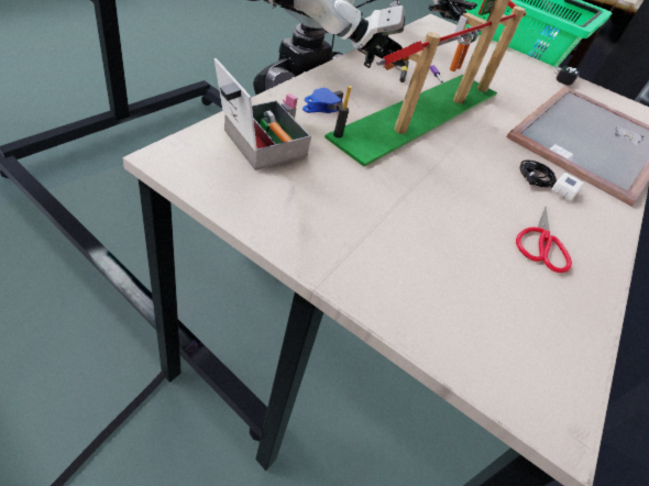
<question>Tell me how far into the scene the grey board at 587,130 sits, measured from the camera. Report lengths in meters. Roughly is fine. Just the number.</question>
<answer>1.04</answer>
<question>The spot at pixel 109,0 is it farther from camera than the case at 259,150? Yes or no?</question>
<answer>yes</answer>
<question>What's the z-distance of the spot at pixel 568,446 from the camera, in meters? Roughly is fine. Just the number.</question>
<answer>0.55</answer>
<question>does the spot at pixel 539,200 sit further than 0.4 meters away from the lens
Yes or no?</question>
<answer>yes</answer>
